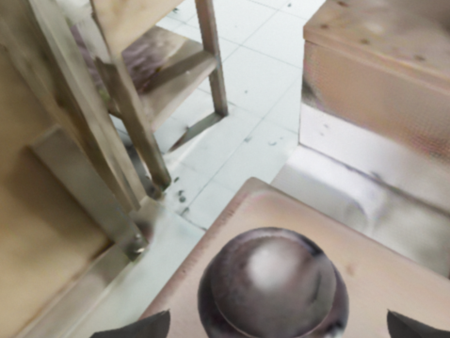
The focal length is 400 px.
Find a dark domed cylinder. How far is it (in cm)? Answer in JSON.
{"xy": [297, 327], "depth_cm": 11.3}
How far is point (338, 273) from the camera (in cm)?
14.2
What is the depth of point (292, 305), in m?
0.12
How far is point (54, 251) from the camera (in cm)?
105.8
